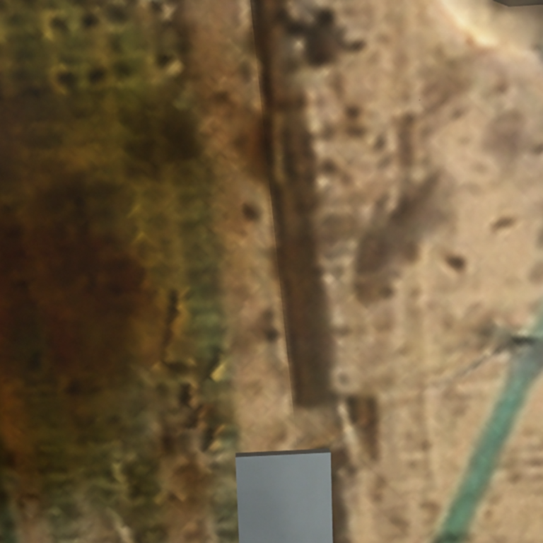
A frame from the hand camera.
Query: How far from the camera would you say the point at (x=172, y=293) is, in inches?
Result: Roughly 7.0 in from the viewpoint.
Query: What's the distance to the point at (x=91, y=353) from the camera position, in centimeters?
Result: Maybe 17.8 cm.
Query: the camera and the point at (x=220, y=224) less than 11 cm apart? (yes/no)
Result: No.
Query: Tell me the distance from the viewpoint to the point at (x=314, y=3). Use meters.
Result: Estimated at 0.168 m.
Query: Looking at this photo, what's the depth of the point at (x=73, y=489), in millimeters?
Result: Roughly 184 mm from the viewpoint.
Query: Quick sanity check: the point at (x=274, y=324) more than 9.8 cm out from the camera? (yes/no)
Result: Yes.
